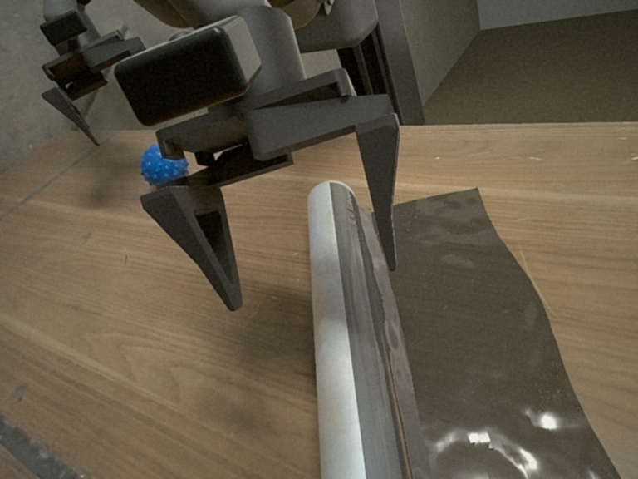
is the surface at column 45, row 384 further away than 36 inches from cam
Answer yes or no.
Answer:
No.
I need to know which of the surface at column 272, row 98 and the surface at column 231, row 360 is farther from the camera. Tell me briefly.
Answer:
The farther one is the surface at column 231, row 360.
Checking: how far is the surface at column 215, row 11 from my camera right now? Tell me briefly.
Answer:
9.0 inches or so.
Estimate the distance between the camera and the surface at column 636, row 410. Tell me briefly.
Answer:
Approximately 9.7 inches.
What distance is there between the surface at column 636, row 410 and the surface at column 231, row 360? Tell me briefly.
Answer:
It's about 10.4 inches.
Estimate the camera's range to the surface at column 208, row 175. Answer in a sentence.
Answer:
The camera is 11.2 inches from the surface at column 208, row 175.
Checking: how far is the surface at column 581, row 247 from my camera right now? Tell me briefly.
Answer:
It's 13.2 inches away.
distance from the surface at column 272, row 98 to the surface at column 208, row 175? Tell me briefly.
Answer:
It comes to 3.1 inches.
